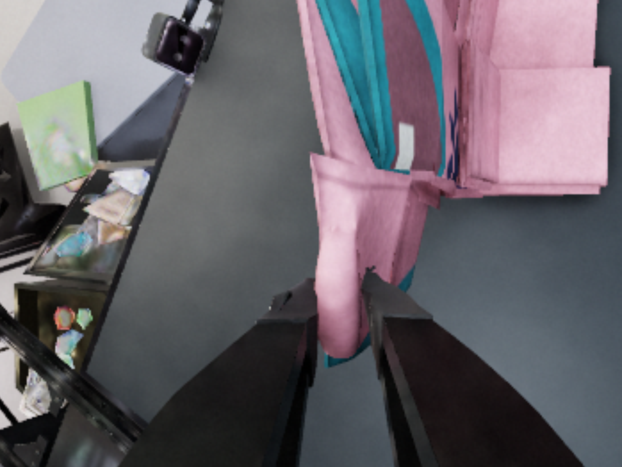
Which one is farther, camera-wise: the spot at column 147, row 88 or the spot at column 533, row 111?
the spot at column 147, row 88
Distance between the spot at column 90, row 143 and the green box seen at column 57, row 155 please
5.0 inches
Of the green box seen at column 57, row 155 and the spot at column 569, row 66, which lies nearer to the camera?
the spot at column 569, row 66
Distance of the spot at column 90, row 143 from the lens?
43.2 inches
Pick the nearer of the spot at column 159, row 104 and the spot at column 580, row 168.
the spot at column 580, row 168
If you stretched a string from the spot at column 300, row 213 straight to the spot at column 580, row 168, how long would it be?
9.3 inches
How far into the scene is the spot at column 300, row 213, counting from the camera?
15.0 inches
